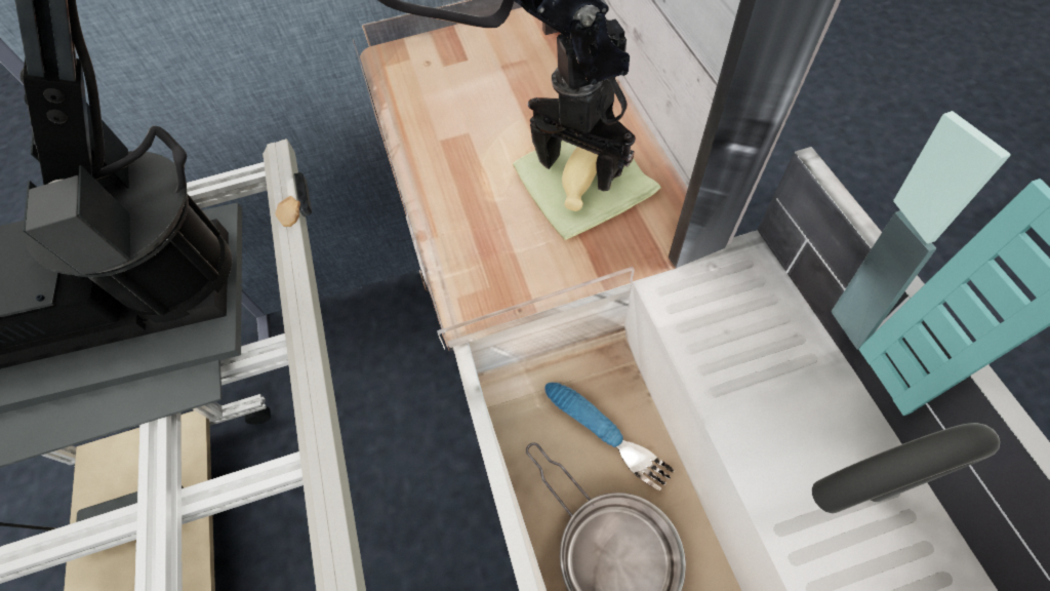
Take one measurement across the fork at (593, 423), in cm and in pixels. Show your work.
Physical span ~ 11.8 cm
Endpoints: (545, 385), (649, 467)
Span in pixels = sqrt((649 - 545)**2 + (467 - 385)**2) = 132 px
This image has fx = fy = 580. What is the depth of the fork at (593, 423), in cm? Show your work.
Distance = focal length * physical span / span in pixels = 580 * 11.8 / 132 = 51.8 cm
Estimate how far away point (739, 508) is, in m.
0.410
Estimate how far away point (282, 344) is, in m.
0.489
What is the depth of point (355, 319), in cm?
112.8
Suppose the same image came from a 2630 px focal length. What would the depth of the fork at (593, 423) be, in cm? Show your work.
Distance = focal length * physical span / span in pixels = 2630 * 11.8 / 132 = 235.1 cm
